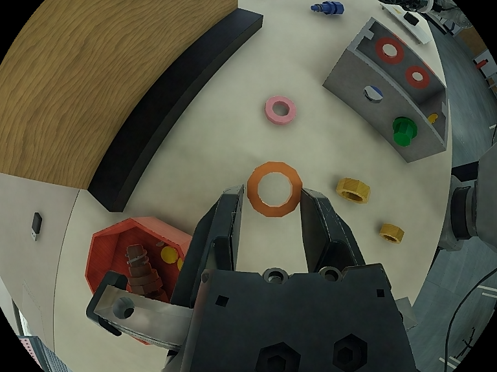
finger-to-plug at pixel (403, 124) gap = 13 centimeters
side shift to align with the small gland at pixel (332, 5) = Right 9 centimeters
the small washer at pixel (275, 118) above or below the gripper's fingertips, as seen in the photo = Above
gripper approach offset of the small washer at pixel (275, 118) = 6 centimeters
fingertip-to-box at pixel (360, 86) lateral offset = Right 8 centimeters
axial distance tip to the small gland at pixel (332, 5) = 19 centimeters
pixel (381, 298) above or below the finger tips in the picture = Below
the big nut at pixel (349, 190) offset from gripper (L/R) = Right 6 centimeters
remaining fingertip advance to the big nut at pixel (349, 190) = 2 centimeters
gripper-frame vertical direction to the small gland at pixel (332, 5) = Up
